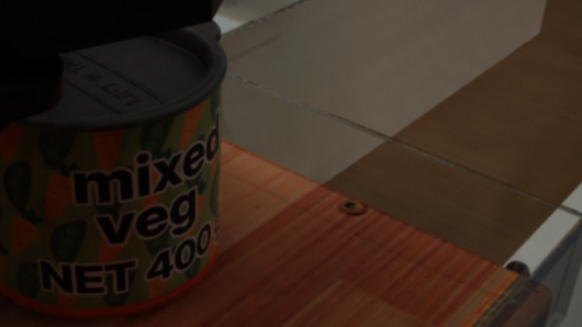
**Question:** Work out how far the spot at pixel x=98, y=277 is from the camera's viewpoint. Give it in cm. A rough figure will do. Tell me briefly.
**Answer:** Looks like 21 cm.

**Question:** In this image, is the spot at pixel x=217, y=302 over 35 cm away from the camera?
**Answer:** No

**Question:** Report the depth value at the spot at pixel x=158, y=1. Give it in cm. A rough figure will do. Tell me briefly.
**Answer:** 11 cm.

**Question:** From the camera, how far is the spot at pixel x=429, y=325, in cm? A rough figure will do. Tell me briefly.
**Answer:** I'd say 23 cm.

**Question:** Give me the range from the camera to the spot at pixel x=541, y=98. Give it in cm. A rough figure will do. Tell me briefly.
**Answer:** Approximately 52 cm.

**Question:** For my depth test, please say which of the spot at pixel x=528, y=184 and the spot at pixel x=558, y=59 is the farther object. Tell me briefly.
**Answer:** The spot at pixel x=558, y=59 sits farther back.

